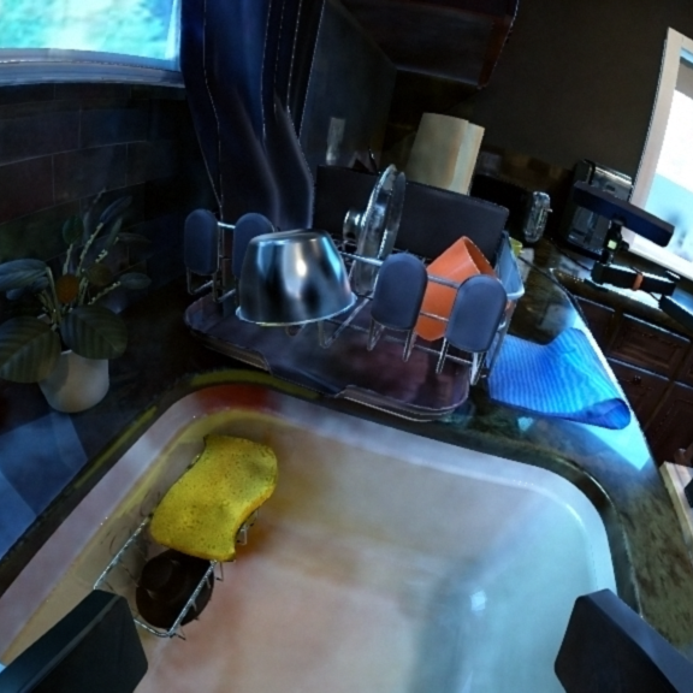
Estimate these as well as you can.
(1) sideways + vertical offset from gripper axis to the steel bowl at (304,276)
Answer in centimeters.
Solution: In the gripper frame, pointing the fingers straight at the steel bowl at (304,276) calls for a shift of 3.1 cm left and 10.2 cm up.
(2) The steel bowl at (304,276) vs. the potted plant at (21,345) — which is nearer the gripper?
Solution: Given the steel bowl at (304,276) and the potted plant at (21,345), the closer one to the gripper is the steel bowl.
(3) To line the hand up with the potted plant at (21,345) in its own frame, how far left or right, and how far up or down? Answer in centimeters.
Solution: Aligning the claw with the potted plant at (21,345) in the end effector's frame takes 20.9 cm left and 5.8 cm up.
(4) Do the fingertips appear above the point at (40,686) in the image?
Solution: Yes.
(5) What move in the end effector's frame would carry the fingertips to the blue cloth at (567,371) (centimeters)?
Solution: The fingertips will meet the blue cloth at (567,371) after a gripper-frame move of 25.9 cm right, 2.8 cm up and 35.6 cm forward.
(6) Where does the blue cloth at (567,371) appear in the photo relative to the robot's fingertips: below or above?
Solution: In the photo, the blue cloth at (567,371) is above the robot's fingertips.
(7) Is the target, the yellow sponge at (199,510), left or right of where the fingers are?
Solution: The yellow sponge at (199,510) is positioned to the gripper's left.
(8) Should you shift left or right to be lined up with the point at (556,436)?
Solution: Relative to my fingers, the point at (556,436) is on my right.
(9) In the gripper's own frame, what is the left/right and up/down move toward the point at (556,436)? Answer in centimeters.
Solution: The alignment correction needed for the point at (556,436) in gripper coordinates is 20.1 cm right and 3.1 cm down.
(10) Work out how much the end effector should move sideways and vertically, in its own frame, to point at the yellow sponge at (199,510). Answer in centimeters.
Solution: Aligning the claw with the yellow sponge at (199,510) in the end effector's frame takes 12.4 cm left and 7.5 cm down.
